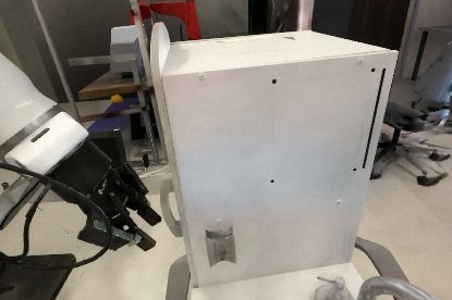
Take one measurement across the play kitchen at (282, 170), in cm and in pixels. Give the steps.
Real size ≈ 28.9 cm
Edge pixels: (177, 170), (371, 170)
Size in pixels = 371 − 177 = 194 px
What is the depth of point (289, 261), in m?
0.478
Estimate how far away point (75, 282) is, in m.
1.484
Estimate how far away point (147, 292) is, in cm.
139.9
